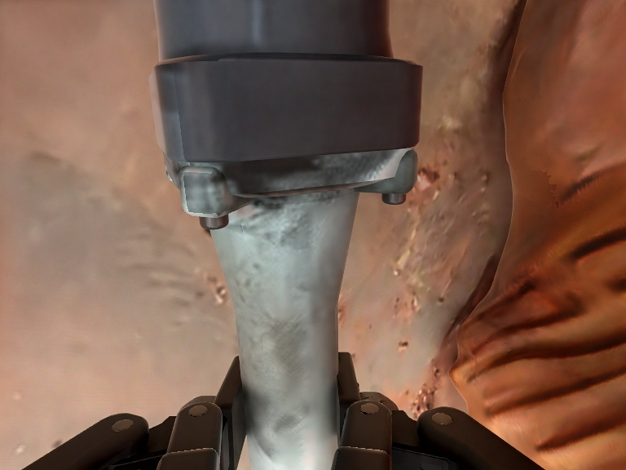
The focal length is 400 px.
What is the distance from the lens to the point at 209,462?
3.31 inches

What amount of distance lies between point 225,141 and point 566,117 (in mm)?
154

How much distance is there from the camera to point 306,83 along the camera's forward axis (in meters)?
0.081

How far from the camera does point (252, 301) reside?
111 millimetres

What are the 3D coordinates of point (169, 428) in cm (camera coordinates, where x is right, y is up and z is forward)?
(-4.0, -5.4, 11.1)

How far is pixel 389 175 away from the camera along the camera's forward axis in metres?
0.097

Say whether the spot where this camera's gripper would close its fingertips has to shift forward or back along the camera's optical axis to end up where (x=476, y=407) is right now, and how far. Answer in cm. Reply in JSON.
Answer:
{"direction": "forward", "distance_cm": 7.4}

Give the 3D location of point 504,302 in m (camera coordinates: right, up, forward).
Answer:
(0.106, -0.037, 0.222)

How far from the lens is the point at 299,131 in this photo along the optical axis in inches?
3.26

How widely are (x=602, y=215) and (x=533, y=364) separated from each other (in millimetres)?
79

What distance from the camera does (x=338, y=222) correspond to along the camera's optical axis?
0.106 m

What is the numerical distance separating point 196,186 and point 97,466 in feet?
0.230

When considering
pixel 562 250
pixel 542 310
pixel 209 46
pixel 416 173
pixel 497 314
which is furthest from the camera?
pixel 497 314

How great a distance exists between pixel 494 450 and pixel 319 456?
0.062 m

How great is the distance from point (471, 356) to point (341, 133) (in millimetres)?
196

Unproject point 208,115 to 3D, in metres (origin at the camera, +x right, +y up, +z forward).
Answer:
(-0.020, 0.023, 0.076)

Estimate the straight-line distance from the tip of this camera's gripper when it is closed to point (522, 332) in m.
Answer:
0.128

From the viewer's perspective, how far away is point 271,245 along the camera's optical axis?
0.101 meters

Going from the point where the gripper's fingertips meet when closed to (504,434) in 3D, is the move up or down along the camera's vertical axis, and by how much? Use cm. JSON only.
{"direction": "down", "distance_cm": 5.0}

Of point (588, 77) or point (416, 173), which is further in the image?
point (588, 77)

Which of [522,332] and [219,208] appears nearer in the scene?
[219,208]

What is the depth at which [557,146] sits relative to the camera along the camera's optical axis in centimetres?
17.4

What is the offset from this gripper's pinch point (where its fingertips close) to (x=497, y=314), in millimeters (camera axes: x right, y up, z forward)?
(112, 11, 69)

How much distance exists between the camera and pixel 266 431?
127mm

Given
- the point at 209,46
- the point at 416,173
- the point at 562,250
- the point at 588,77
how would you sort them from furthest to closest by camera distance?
the point at 562,250 > the point at 588,77 > the point at 416,173 > the point at 209,46

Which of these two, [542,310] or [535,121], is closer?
[535,121]

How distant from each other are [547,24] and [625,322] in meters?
0.133
